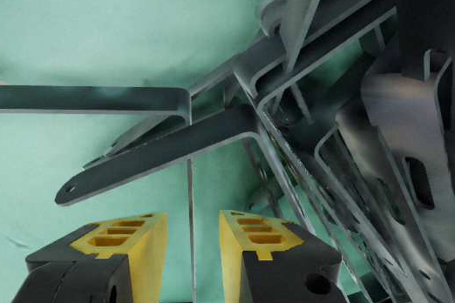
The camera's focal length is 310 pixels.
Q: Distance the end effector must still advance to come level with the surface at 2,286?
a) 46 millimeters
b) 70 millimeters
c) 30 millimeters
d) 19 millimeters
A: a
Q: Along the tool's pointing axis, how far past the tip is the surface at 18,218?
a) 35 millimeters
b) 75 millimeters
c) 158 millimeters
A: a
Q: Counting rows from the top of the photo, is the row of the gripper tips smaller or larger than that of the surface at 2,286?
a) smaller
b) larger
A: a
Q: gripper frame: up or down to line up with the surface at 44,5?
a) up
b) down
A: a
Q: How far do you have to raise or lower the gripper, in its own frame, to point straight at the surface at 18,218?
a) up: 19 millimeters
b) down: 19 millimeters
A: b
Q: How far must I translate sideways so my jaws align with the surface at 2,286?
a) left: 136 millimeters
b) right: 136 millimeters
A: a
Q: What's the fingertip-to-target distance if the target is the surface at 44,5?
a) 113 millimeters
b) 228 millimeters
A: a
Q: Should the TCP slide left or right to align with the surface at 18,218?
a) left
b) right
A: a
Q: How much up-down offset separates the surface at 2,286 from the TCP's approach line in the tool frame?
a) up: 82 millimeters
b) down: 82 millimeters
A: b
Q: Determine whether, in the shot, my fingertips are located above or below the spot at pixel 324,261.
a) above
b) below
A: a
